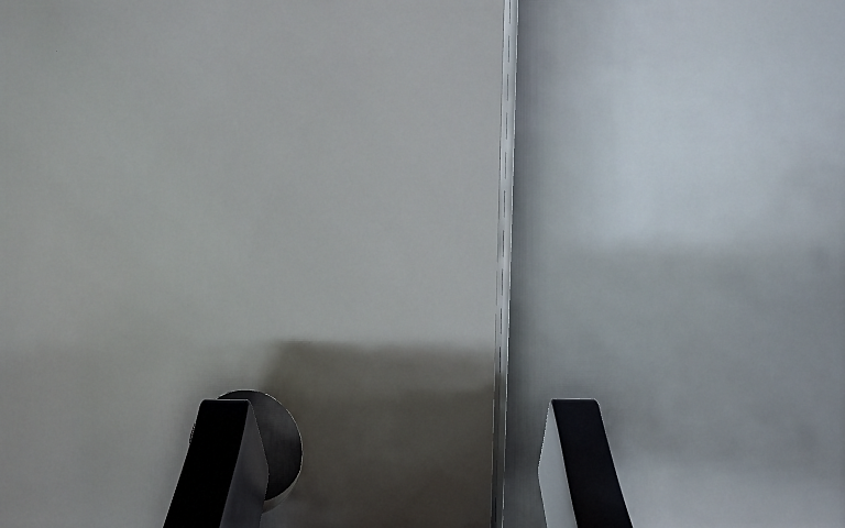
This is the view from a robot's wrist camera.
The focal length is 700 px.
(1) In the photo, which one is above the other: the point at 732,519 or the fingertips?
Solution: The fingertips
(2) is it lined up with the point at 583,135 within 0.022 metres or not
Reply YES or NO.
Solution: NO
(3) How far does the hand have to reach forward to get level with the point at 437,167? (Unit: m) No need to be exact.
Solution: 0.02 metres
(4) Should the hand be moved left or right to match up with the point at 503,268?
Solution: Right
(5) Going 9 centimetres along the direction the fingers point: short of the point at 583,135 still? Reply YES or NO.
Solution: NO
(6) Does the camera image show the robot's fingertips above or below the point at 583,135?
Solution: Below
